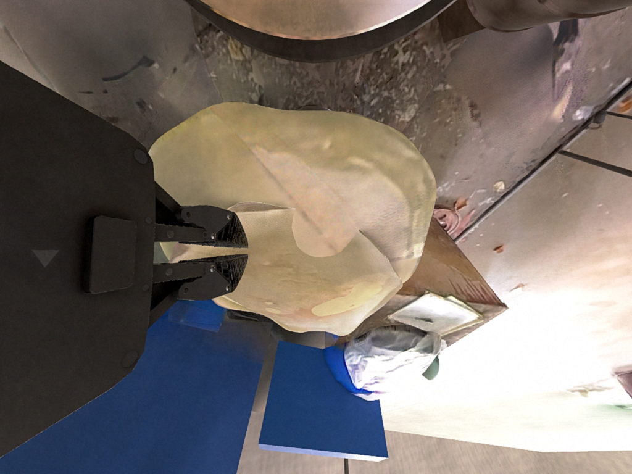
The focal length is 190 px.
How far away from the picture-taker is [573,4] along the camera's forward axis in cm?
31.8

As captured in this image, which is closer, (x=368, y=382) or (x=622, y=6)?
(x=622, y=6)

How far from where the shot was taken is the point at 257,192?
0.695 ft

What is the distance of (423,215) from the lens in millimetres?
246

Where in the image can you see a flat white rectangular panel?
(452,314)

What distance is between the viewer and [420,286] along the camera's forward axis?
64.8 centimetres

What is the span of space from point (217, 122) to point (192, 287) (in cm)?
16.8

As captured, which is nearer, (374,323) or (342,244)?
(342,244)

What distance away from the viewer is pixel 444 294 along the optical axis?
2.087 feet

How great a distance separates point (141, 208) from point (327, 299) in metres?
0.300

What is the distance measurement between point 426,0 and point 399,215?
0.174 m

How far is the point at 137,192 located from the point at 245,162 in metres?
0.149

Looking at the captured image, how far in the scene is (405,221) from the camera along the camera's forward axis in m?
0.236

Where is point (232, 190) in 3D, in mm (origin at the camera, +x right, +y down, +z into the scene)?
(-94, -53, 213)

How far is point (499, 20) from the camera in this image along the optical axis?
442 millimetres

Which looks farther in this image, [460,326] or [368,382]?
[368,382]

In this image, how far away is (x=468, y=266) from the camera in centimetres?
78.4

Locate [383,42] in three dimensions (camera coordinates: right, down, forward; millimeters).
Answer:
(67, -194, 189)
